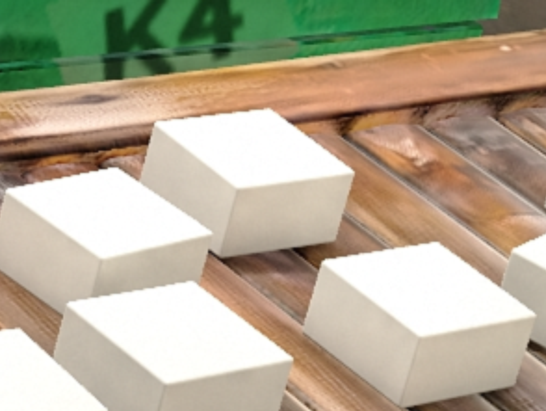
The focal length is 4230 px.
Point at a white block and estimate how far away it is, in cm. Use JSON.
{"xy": [416, 307], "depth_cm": 127.1}
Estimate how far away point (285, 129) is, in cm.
136.2
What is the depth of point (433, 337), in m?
1.26
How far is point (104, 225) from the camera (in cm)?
126.7
